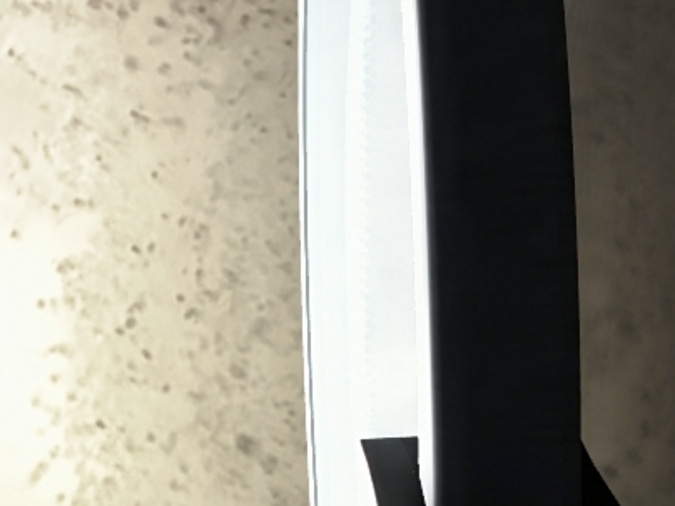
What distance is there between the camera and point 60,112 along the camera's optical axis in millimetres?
571

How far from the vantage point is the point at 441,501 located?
0.465ft

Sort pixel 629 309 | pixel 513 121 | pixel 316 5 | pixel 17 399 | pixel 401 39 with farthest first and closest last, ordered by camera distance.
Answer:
1. pixel 17 399
2. pixel 316 5
3. pixel 629 309
4. pixel 401 39
5. pixel 513 121

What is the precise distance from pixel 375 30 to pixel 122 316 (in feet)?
0.996

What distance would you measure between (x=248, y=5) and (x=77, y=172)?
0.337 ft

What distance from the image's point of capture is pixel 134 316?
56.6 cm

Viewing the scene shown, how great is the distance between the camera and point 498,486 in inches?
5.51

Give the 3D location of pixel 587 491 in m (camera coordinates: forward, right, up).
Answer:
(0.152, 0.028, -0.027)

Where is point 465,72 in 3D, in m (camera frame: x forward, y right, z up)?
(0.141, 0.013, 0.019)

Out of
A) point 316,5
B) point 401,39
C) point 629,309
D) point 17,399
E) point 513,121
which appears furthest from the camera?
point 17,399

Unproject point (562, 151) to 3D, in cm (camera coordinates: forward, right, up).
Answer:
(13.9, 2.3, 1.0)

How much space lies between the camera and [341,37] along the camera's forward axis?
36.4 centimetres

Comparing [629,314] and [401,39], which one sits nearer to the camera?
[401,39]

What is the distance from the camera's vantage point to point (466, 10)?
0.142 m

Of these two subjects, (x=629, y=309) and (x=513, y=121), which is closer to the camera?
(x=513, y=121)

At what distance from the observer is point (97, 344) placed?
1.849 ft

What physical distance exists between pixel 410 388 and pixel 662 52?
0.133 metres

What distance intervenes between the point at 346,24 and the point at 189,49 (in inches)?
9.21

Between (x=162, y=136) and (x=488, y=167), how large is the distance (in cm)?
44.6

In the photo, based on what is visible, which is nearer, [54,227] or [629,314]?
[629,314]

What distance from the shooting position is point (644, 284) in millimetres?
349

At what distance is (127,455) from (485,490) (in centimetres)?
43.7

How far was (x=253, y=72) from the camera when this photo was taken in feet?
1.903
